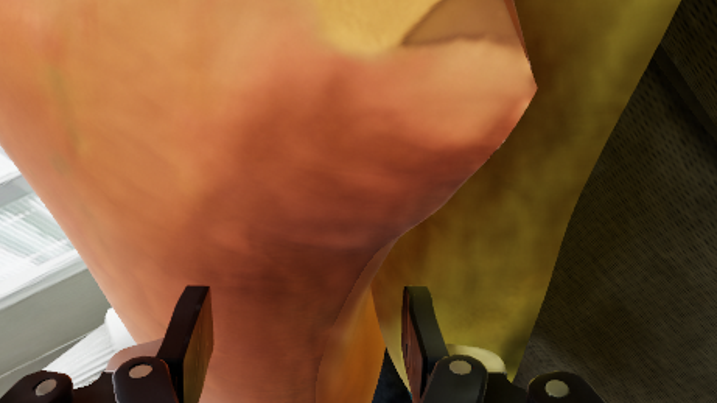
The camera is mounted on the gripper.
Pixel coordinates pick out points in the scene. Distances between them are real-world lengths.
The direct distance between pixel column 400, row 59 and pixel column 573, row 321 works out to 33.1 centimeters.
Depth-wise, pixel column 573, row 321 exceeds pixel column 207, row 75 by 27.5 centimeters.
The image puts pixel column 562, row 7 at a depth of 16.0 centimeters.
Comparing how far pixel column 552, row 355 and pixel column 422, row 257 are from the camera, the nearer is pixel column 422, row 257.
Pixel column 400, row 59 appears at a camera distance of 10.7 centimeters.
